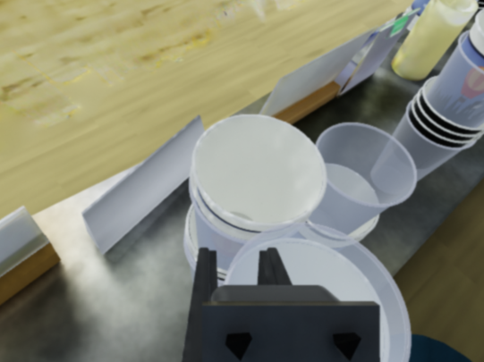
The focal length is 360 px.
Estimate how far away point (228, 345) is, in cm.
5.3
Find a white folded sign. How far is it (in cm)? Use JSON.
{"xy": [152, 174], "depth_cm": 48.3}
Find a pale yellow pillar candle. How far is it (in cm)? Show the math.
Pixel: (424, 42)
Edge pixels: (416, 22), (449, 46)
Size in pixels = sqrt((449 - 416)^2 + (46 - 22)^2) = 41 px
Physical size: about 7.1 cm
Distance from the camera = focal length * physical size / size in pixels = 360 * 7.1 / 41 = 62.3 cm
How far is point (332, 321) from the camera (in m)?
0.055
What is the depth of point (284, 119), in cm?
59.6
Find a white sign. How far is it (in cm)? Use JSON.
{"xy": [12, 241], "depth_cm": 37.3}
